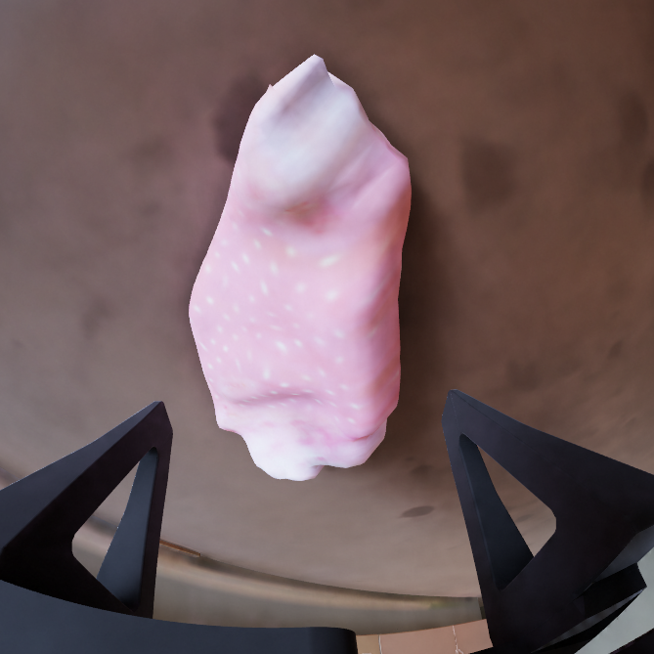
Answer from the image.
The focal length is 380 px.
Q1. Say which is more distant from the camera: the surface at (x=332, y=225) or the surface at (x=288, y=368).
A: the surface at (x=332, y=225)
B: the surface at (x=288, y=368)
A1. B

Q2. Quick one: depth of the surface at (x=478, y=367)?
A: 119mm
B: 200mm
A2. B

Q3. How far away does the surface at (x=148, y=506) sit from the point where this was shot?
A: 153mm
B: 89mm
A3. B

Q4. How far apart, point to point, are the surface at (x=478, y=367) and the surface at (x=319, y=245)?
A: 78mm
B: 134mm
A4. B

Q5. So how far away from us is the surface at (x=160, y=205) in this picture?
A: 128mm
B: 221mm
A5. A

